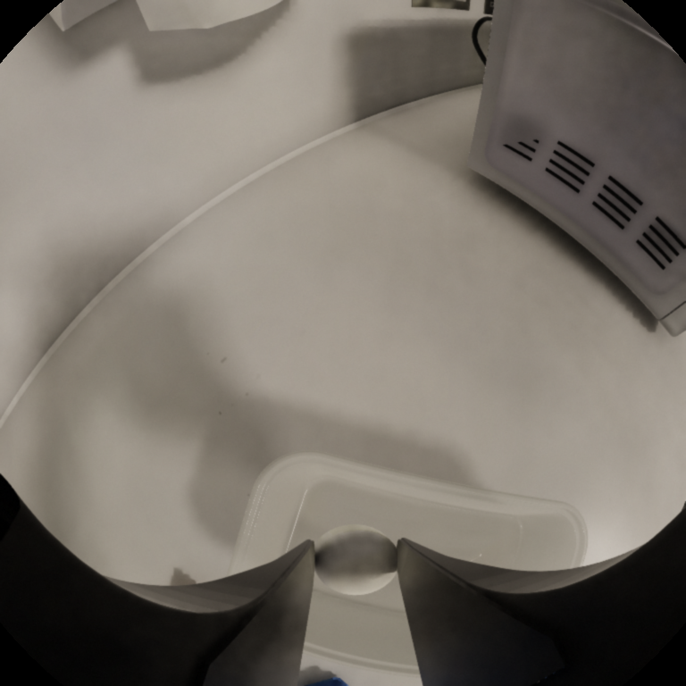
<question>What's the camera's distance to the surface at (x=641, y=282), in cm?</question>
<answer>17.7</answer>
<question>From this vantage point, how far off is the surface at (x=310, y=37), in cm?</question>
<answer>20.2</answer>
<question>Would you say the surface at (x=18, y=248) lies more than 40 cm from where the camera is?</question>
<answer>Nope.</answer>
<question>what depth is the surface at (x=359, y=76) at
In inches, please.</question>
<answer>10.9</answer>
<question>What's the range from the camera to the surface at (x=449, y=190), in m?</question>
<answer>0.273</answer>
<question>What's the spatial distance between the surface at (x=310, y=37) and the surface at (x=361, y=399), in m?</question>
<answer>0.358</answer>
